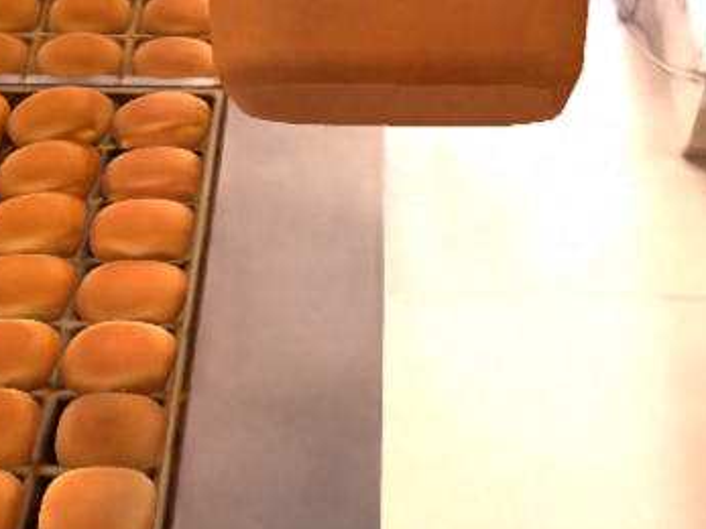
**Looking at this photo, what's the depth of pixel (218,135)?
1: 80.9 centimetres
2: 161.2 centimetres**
1

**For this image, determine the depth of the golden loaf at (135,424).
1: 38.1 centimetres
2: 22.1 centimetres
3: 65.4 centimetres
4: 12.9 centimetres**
3

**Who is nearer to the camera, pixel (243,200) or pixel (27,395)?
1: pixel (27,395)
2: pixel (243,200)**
1

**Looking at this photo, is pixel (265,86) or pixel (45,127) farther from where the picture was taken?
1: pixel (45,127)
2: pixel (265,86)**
1

